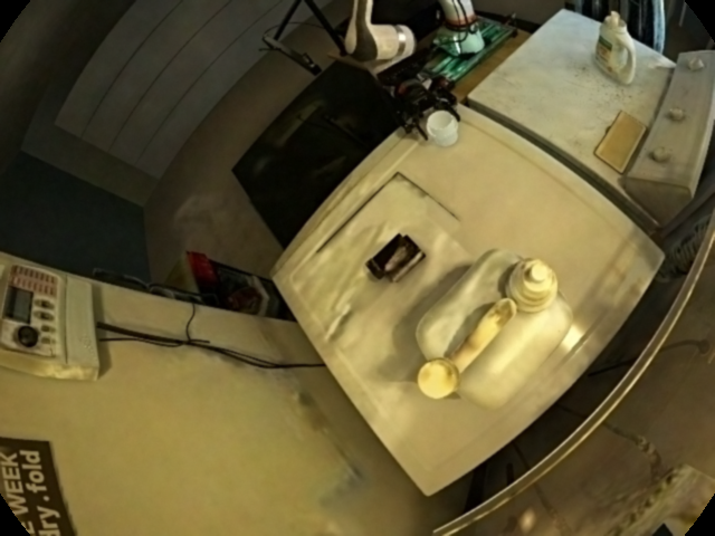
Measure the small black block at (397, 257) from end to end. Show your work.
True span ~ 10.4 cm
Endpoints: (376, 277), (414, 242)
Span in the image = sqrt((414 - 376)**2 + (277 - 242)**2) = 52 px
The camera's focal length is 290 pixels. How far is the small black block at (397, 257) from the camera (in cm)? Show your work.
Depth = focal length * true span / span in the image = 290 * 10.4 / 52 = 58.0 cm
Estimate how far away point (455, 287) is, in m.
0.37
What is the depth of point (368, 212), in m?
0.67
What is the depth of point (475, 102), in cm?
71.0
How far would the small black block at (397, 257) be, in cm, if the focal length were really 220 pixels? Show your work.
Depth = focal length * true span / span in the image = 220 * 10.4 / 52 = 44.0 cm
